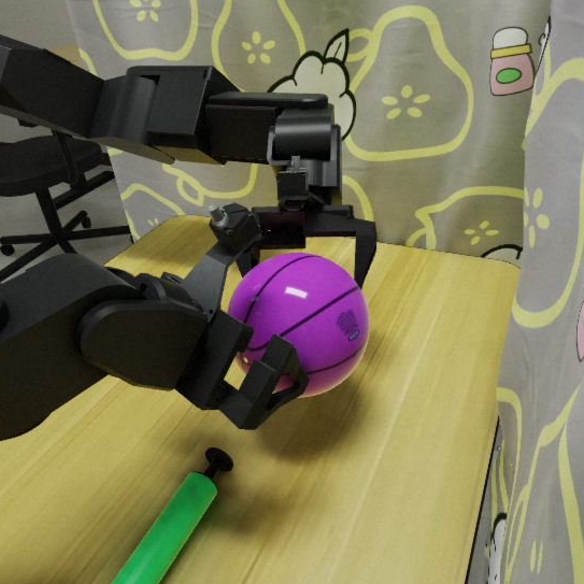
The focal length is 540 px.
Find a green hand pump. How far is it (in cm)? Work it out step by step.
Location: (153, 557)
Opposite edges: (137, 547), (168, 568)
Size in the image = sqrt((168 - 137)**2 + (568 - 547)**2) = 37 px
Actual size ~ 2.9 cm
Distance = focal length * actual size / size in the image = 540 * 2.9 / 37 = 42.3 cm
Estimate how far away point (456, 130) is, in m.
0.727
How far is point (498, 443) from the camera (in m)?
0.988
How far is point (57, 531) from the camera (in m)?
0.462
